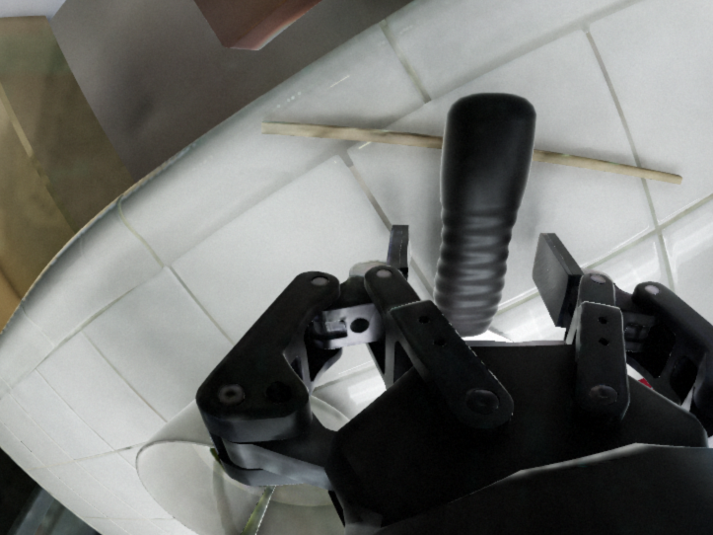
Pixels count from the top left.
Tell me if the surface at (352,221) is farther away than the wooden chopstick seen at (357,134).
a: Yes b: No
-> a
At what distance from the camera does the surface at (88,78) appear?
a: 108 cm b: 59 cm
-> a
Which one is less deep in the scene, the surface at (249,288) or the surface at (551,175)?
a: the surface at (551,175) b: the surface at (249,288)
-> a
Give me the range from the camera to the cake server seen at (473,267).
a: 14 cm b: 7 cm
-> a
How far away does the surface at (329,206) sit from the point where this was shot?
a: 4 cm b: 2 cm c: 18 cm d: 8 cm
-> c
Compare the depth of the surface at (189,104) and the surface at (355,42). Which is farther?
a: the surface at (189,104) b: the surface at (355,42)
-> a
